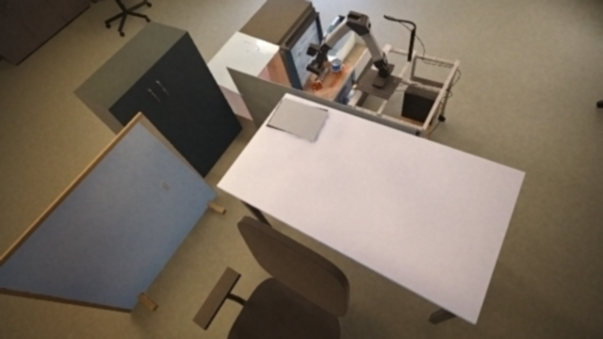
Looking at this photo, is the spot at [383, 92] or the spot at [568, 115] farther from where the picture was taken?
Answer:
spot at [568, 115]
Looking at this photo, is the grey rectangular slab at [293, 123] or the spot at [231, 146] farther from where the picture was taken?
Answer:
spot at [231, 146]
Looking at this photo, is the spot at [216, 240] or the spot at [488, 27] farther from where the picture was taken?
Answer:
spot at [488, 27]
Looking at this photo, is the spot at [509, 27] or the spot at [221, 221] farther from where the picture was taken?
Answer:
spot at [509, 27]
Measure the spot at [216, 240] to the grey rectangular slab at [293, 123], straight line. (Unit: m) Leave out the unit.
Answer:
1.09
